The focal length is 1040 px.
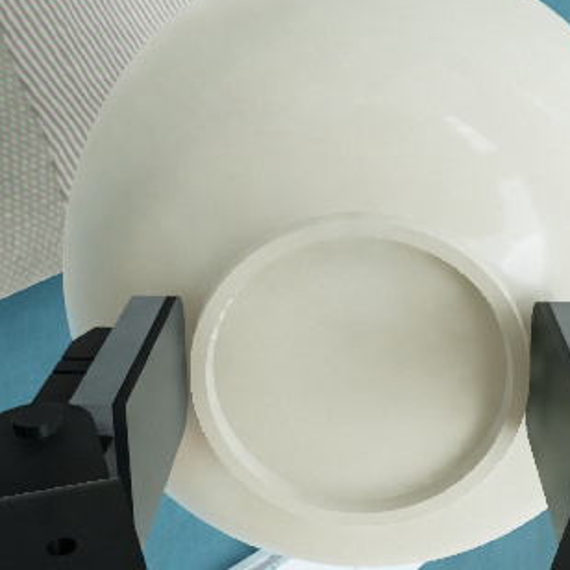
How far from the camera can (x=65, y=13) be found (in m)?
0.284

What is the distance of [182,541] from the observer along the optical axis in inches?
16.32

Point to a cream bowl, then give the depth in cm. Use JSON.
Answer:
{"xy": [472, 154], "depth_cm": 15.0}

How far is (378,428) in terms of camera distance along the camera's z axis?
0.161m

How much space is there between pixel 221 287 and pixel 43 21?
15.5cm

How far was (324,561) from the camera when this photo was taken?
18.3cm

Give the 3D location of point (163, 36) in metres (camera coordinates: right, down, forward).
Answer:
(-0.021, -0.044, 0.183)

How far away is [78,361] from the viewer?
0.141m

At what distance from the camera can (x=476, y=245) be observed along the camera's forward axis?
14.9 cm

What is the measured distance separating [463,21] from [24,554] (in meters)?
0.110

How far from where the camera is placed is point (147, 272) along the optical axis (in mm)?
160

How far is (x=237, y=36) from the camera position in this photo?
0.164 m

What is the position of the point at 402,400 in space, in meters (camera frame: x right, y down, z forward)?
(0.018, 0.018, 0.159)
